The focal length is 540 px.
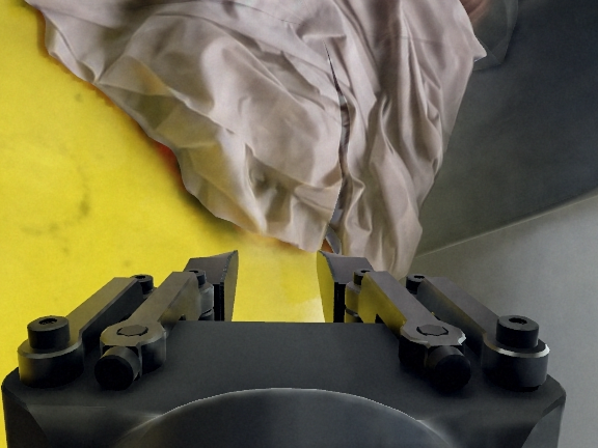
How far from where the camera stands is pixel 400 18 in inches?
16.23

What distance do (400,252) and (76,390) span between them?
0.393 metres

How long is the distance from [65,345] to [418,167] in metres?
0.404

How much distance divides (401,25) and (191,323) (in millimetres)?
362

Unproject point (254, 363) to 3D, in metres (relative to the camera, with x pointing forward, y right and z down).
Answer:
(0.094, -0.008, 0.025)

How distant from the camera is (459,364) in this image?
0.280 feet

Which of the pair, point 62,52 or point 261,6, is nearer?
point 62,52

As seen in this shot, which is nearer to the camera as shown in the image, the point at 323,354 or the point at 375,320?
the point at 323,354

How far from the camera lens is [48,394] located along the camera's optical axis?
8.2 centimetres

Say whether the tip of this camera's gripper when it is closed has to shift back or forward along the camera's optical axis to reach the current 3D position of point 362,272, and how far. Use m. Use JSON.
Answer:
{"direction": "back", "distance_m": 0.065}

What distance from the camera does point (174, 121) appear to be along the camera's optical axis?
32.5cm

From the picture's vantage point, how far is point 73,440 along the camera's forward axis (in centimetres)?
7.5

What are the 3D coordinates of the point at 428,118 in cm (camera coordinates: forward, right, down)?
(44.8, 10.6, -8.7)

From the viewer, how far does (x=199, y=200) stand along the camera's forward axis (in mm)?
341

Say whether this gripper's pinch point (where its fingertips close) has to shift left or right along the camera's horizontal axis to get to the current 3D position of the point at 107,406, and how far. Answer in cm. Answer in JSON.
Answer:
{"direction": "left", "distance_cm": 2.0}

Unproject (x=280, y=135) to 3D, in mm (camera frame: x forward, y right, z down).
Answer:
(364, -12, -60)

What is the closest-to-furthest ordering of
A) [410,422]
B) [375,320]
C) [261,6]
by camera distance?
[410,422] → [375,320] → [261,6]

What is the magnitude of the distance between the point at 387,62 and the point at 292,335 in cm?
36.3

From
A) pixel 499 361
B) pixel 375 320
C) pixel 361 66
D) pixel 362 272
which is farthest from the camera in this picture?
pixel 361 66

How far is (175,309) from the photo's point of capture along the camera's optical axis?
109 mm

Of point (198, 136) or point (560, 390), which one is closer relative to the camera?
point (560, 390)

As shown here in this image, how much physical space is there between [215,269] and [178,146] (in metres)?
0.197

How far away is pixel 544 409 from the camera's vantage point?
3.29 inches

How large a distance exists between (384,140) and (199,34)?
0.564 feet

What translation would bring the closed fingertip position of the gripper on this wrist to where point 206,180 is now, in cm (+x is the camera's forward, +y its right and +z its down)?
(13.4, -5.1, -4.1)

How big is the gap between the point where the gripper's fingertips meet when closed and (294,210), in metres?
0.182

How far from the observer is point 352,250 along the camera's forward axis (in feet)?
1.378
